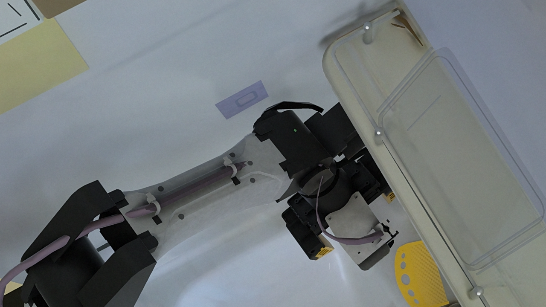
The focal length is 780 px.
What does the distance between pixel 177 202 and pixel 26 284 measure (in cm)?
15.9

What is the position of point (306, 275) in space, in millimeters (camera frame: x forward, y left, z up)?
(1109, -47, -173)

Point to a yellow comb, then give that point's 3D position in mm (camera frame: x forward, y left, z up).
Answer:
(409,269), at (1001, -175, -149)

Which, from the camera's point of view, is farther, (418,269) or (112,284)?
(418,269)

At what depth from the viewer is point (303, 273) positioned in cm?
110.6

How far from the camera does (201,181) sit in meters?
0.70

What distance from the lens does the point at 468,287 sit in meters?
0.70

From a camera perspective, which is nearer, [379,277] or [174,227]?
[174,227]

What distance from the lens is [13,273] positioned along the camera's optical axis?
69.6 centimetres

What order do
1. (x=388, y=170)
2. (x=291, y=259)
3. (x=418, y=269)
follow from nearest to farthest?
(x=388, y=170)
(x=418, y=269)
(x=291, y=259)

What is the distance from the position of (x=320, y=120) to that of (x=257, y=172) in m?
0.13

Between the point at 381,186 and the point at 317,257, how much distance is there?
0.421ft

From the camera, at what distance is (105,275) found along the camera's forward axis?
2.129ft

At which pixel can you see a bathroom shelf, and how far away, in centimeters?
(454, 252), 68.5 centimeters

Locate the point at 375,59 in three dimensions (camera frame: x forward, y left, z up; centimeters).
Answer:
(77.2, -10.1, 9.3)

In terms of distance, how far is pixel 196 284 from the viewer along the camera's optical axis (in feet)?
3.40

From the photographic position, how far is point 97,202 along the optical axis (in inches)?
25.88

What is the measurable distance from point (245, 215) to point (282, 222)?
51 millimetres

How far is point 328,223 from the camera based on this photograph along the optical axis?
921 mm
